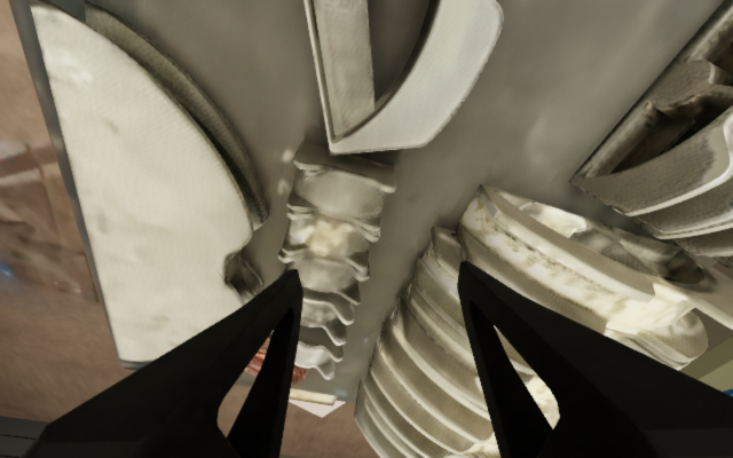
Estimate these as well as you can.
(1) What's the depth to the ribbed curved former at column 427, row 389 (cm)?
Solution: Maybe 20.7 centimetres.
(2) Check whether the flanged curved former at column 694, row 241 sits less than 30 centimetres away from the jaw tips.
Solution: yes
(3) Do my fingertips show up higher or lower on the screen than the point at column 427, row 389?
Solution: The fingertips are higher in the 2D image.
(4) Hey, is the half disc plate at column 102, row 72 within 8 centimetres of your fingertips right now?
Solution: no
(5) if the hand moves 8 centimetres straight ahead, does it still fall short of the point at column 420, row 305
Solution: no
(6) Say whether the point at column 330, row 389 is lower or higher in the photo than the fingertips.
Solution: The point at column 330, row 389 is lower in the photo.
